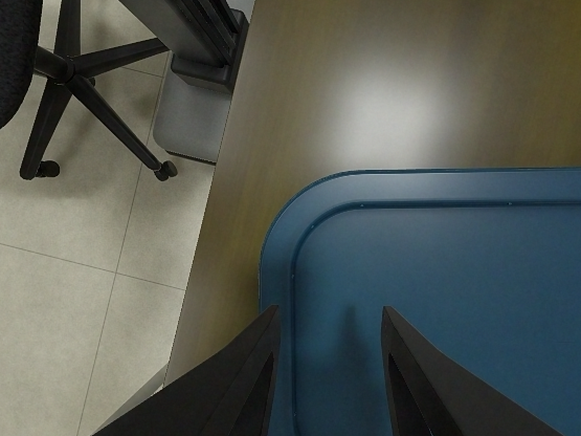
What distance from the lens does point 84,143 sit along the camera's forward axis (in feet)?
3.463

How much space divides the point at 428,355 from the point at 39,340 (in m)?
1.329

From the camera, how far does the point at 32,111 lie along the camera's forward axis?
107.4 cm

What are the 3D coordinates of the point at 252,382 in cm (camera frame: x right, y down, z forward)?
(-0.8, 3.8, 7.9)

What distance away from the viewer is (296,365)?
6.51 inches

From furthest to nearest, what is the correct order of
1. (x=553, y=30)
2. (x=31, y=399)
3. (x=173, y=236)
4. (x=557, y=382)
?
(x=31, y=399) > (x=173, y=236) > (x=553, y=30) > (x=557, y=382)

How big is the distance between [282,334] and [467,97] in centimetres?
19.3

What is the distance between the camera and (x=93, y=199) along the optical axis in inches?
41.65

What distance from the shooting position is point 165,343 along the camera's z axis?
104.3cm

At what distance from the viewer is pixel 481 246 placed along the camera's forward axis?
0.150m

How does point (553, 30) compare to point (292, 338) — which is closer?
point (292, 338)

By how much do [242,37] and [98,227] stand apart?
2.346 feet

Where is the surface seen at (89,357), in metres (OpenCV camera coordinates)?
(-0.592, 0.419, 1.078)

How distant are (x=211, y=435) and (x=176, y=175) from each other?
100.5 cm

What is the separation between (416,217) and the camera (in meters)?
0.154

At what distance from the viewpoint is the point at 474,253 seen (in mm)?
151

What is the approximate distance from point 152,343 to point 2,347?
45.6cm

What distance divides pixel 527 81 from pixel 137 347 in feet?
3.785

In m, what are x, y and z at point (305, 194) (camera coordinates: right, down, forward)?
(0.008, -0.012, 0.158)

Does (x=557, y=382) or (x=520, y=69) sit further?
(x=520, y=69)

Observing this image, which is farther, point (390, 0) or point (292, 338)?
point (390, 0)

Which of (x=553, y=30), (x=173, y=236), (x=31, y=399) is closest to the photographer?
(x=553, y=30)

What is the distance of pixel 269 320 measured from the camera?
9.6 cm
